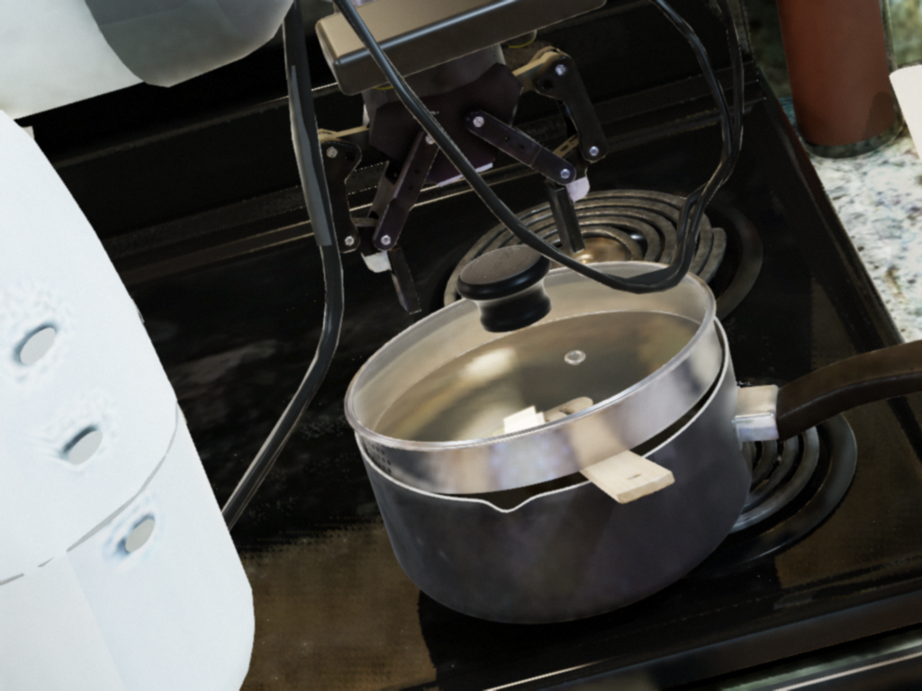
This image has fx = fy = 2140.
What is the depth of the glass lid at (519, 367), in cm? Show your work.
Physical size ≈ 20.2 cm
Edges: (361, 436), (708, 286)
Apparent size = √((708 − 361)² + (436 − 286)²) = 378 px
Depth = focal length × physical size / apparent size = 2140 × 20.2 / 378 = 114.4 cm
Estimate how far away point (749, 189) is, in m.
1.476
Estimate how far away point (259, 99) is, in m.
1.577
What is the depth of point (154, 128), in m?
1.581
